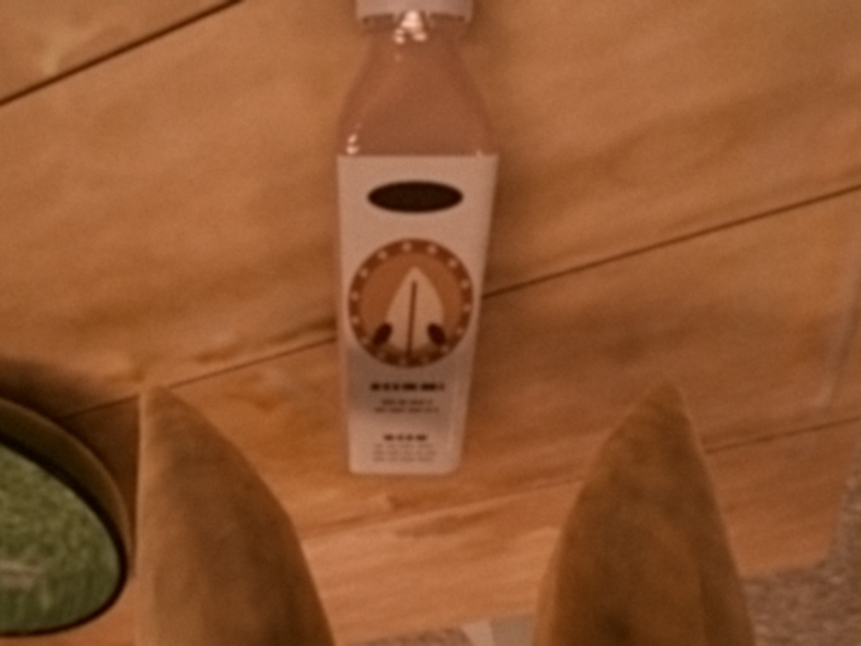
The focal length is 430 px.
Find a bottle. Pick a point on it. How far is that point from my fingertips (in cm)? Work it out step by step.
Where the fingertips would meet: at (406, 360), depth: about 15.2 cm
Bottle: at (390, 237), depth: about 14.7 cm
Ahead = object depth - fingertip depth = 14.7 - 15.2 = -0.5 cm
Right of the fingertips: about -0.6 cm
Down from the fingertips: about -4.3 cm
Straight-line distance = sqrt(ahead^2 + right^2 + down^2) = sqrt((-0.5)^2 + (-0.6)^2 + (-4.3)^2) = 4.4 cm
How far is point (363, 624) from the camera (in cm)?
36.8
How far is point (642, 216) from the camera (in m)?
0.200
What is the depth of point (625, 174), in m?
0.191
